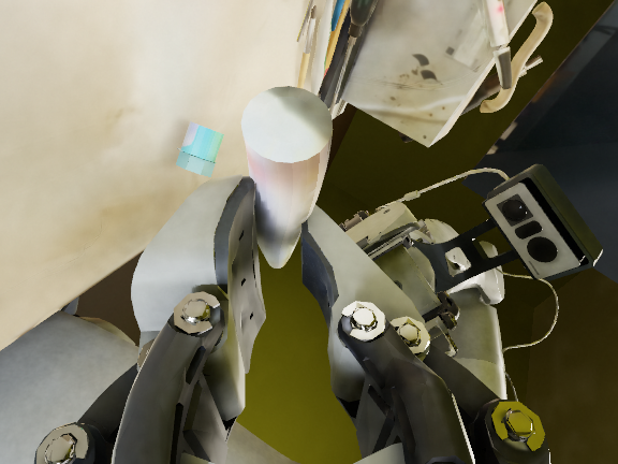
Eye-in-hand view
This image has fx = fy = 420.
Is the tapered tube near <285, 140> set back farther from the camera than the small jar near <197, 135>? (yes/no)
No.

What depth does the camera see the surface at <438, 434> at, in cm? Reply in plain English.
Depth: 6.3 centimetres.

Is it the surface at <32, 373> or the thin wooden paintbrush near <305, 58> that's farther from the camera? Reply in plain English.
Farther: the thin wooden paintbrush near <305, 58>

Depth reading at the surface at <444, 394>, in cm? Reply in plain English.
6.7 centimetres.

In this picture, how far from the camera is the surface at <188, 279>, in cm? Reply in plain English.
It's 8.2 centimetres away.

